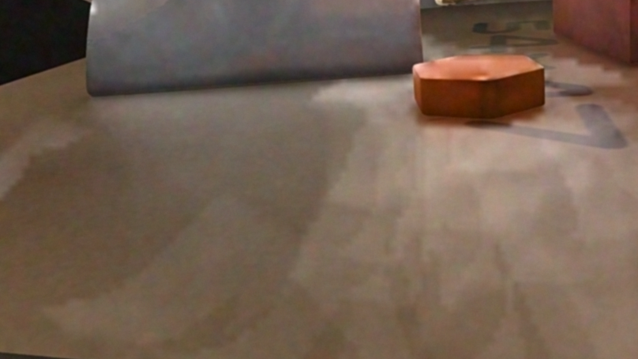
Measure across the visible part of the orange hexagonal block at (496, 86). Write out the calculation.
True size ≈ 5.0 cm
Endpoints: (413, 86), (544, 86)
Size in the image = 544 − 413 = 131 px
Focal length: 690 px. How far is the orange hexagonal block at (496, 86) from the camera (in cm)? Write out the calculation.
Distance = focal length × true size / size in the image = 690 × 5.0 / 131 = 26.3 cm
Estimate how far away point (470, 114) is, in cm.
25.4
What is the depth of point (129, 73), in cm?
35.5
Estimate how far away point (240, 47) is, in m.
0.348
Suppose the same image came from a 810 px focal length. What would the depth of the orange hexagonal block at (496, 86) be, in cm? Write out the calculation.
Distance = focal length × true size / size in the image = 810 × 5.0 / 131 = 30.9 cm
